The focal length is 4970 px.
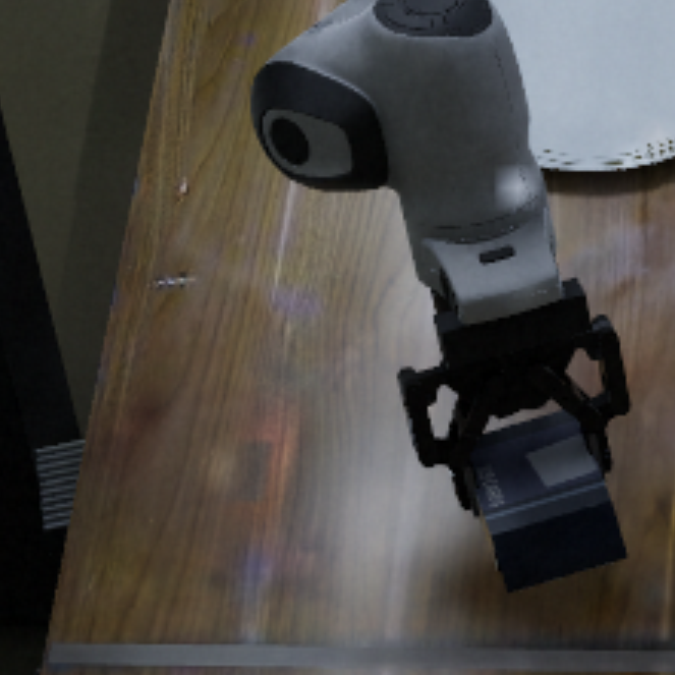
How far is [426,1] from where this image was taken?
2953 mm

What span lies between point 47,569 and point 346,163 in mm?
1304

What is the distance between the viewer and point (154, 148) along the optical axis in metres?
3.429

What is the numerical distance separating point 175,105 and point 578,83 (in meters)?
0.281

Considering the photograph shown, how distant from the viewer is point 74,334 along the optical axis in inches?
177.72

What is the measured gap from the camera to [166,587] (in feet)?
10.378

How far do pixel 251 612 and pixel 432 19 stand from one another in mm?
426

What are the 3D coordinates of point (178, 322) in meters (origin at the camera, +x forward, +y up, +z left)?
(3.316, 0.010, 0.106)

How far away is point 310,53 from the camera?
2.994 m

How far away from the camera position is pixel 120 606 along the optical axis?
3.158 m

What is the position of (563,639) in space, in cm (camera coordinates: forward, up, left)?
(309.5, -18.8, -14.1)

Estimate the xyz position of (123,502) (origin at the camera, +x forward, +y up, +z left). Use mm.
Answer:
(3216, -106, 138)

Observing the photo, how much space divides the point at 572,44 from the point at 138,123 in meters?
1.290

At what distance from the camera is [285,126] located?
9.843 ft

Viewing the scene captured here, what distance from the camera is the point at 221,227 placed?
3370mm

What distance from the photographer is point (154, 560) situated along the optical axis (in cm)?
318.0
